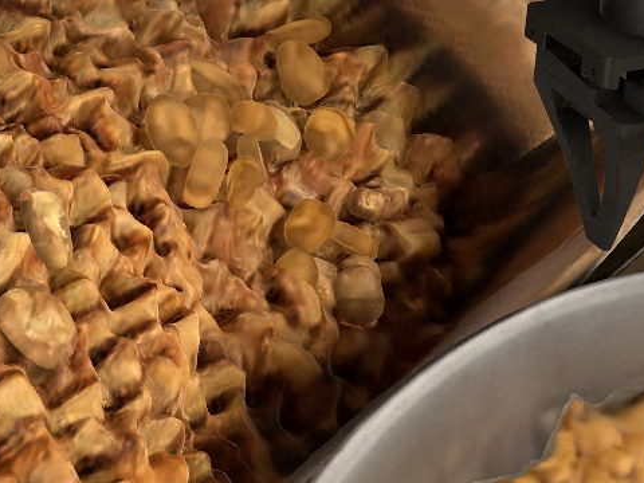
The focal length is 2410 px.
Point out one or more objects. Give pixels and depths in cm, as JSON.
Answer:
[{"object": "fried snack", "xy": [374, 201], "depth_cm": 119.5}]

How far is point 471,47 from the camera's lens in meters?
1.189

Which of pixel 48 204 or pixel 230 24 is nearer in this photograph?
pixel 48 204

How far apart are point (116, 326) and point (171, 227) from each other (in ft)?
0.257

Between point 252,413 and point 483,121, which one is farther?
point 483,121

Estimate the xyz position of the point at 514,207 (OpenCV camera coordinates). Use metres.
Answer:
(0.096, -0.017, 1.200)

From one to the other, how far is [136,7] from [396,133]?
0.147 metres

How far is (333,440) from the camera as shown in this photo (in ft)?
3.580

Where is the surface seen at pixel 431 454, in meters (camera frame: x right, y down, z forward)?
(0.046, 0.089, 1.011)

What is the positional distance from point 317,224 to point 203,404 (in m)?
0.133

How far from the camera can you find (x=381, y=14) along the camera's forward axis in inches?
47.94

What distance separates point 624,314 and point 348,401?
146 millimetres

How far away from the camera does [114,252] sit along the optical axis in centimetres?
102.7

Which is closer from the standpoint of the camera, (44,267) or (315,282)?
(44,267)

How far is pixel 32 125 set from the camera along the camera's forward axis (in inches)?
43.18

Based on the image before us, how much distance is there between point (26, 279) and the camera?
981mm

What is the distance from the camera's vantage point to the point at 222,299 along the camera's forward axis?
1.115 metres

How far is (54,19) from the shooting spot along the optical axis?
1158 mm
